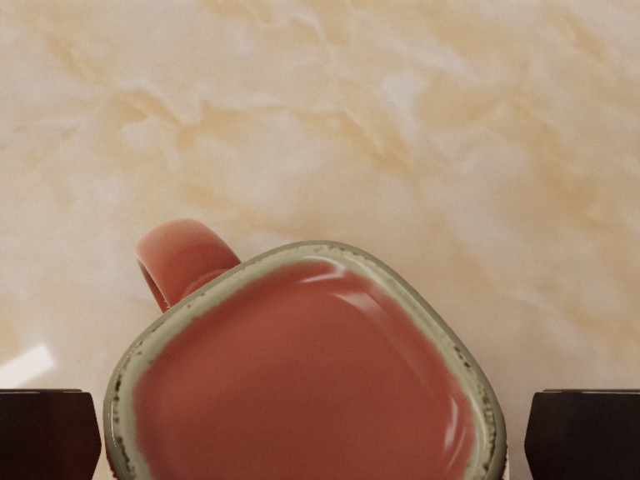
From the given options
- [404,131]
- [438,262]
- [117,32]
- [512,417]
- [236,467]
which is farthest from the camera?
[117,32]

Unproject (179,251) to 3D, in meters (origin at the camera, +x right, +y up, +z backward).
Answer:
(-0.023, -0.002, -0.123)

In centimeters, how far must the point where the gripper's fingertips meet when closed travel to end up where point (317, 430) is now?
2.1

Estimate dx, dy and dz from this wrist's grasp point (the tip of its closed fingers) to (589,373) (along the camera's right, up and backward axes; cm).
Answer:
(6.8, -0.7, -7.3)

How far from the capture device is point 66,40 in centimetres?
24.4

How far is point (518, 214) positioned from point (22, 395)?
6.08 inches

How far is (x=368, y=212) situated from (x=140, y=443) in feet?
0.427

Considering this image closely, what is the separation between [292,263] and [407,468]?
0.030m

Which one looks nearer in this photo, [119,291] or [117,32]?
[119,291]

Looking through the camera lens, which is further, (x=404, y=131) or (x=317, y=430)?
(x=404, y=131)

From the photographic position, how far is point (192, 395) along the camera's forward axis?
0.305 ft

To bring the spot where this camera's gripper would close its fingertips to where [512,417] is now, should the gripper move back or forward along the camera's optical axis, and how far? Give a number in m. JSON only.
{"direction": "forward", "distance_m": 0.068}

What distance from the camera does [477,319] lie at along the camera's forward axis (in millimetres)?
193

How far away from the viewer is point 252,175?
216 mm

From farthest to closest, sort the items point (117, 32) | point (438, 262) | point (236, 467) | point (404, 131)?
1. point (117, 32)
2. point (404, 131)
3. point (438, 262)
4. point (236, 467)

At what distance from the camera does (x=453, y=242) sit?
0.671 feet

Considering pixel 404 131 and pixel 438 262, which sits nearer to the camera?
pixel 438 262

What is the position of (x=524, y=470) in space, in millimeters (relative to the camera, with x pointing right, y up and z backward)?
(47, -53, -174)

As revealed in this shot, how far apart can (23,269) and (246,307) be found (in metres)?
0.125

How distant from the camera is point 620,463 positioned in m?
0.080

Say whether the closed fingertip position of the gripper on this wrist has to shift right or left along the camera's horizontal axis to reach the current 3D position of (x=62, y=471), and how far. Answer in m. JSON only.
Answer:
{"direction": "left", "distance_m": 0.032}

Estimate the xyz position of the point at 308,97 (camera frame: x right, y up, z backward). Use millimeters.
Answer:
(-3, 44, -231)

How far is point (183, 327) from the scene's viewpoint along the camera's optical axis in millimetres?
95

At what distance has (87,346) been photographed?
7.50 inches

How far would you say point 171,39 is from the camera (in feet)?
0.799

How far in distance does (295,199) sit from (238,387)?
0.122m
